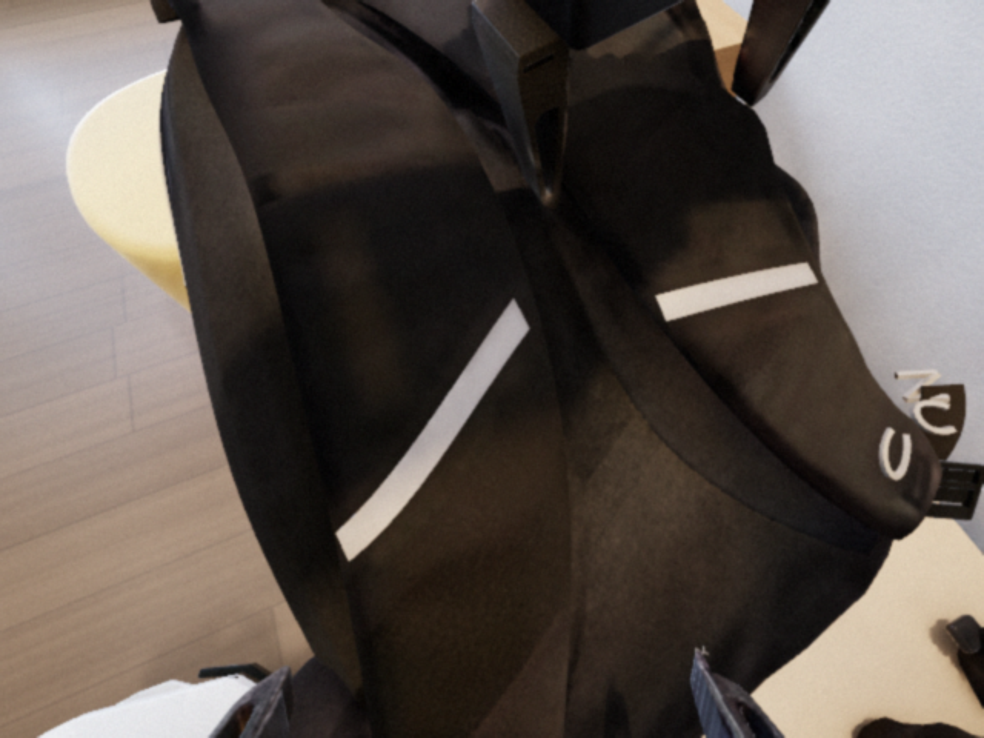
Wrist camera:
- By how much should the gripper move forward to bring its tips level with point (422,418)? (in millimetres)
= 45
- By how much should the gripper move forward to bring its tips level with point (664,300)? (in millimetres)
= 78
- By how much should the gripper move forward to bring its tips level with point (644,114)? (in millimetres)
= 120
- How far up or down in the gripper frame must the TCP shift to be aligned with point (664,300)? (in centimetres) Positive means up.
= 7.8
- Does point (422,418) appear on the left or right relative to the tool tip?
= left
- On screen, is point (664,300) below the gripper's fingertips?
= no
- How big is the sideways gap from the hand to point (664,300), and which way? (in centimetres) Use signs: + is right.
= 5.8
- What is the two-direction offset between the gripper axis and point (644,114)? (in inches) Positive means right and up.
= (2.3, 5.7)
